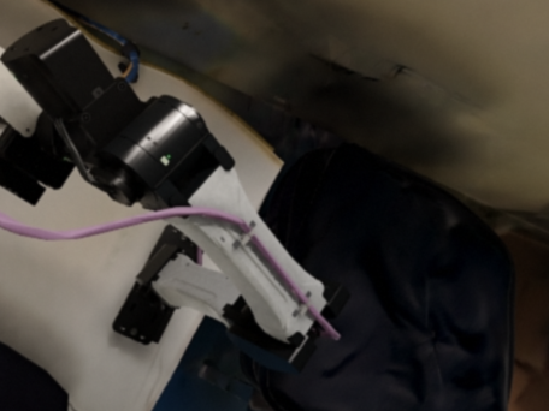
The spot at pixel [94, 150] — depth in cm? Tell me briefly.
38.8 centimetres or so.
ok so the spot at pixel [456, 162] and the spot at pixel [364, 277], which one is further away from the camera in this shot
Answer in a sentence.
I'd go with the spot at pixel [456, 162].
Which is nearer in depth, the spot at pixel [245, 111] or the spot at pixel [379, 174]? Answer in a sentence.
The spot at pixel [379, 174] is closer to the camera.
